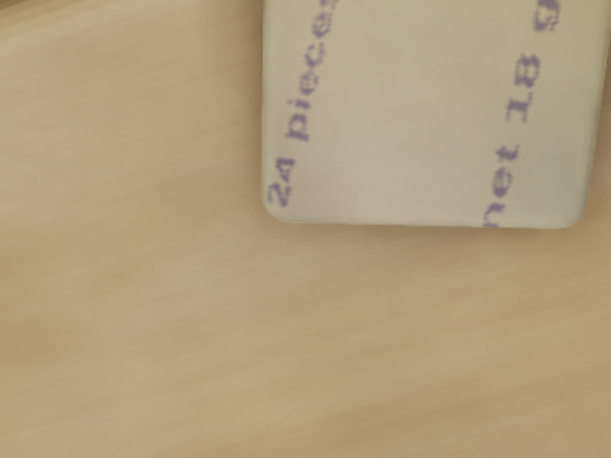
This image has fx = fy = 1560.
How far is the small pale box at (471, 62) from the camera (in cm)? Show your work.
Real span ≈ 4.3 cm
Opposite edges: (263, 58), (605, 66)
Apparent span = sqrt((605 - 263)^2 + (66 - 58)^2) = 342 px
Distance = focal length * real span / apparent span = 1560 * 4.3 / 342 = 19.6 cm
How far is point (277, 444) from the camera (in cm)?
25.5
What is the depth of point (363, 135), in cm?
20.0
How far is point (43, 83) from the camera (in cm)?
22.1
